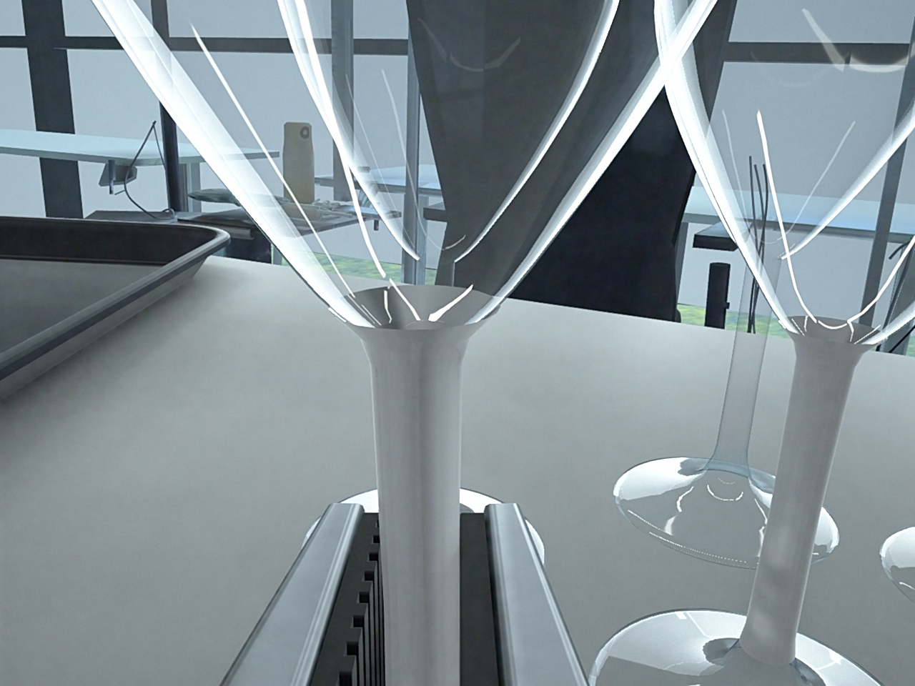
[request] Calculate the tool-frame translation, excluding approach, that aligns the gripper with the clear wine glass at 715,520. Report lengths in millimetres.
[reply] right: 79 mm / down: 44 mm
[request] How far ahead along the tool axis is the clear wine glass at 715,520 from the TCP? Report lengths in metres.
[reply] 0.122 m
